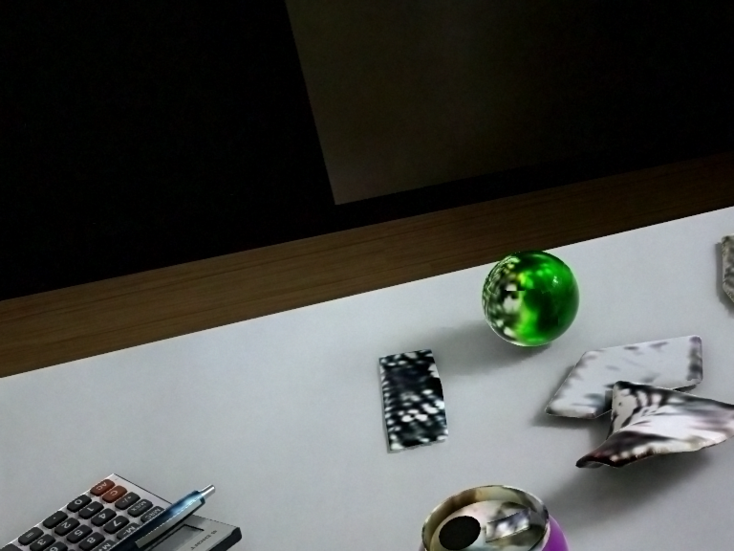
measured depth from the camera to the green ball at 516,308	0.912 meters.
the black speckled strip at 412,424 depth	0.890 meters.
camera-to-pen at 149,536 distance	0.804 meters.
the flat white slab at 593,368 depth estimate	0.890 meters.
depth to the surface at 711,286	0.962 meters.
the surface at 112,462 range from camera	0.929 meters.
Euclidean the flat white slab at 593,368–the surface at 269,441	0.212 meters.
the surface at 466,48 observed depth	2.588 meters.
